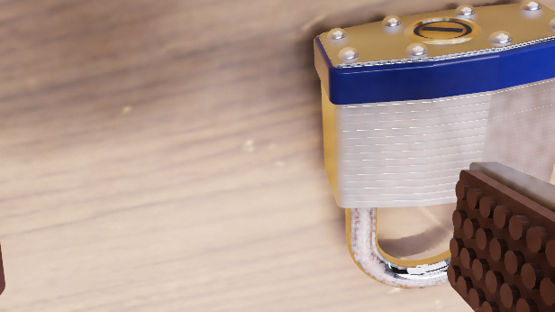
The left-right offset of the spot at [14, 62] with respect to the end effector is 50 mm left.
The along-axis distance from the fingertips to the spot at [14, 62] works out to 37 mm.
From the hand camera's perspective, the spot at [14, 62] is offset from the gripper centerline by 24 mm up.
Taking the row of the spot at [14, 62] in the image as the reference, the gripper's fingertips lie below it.
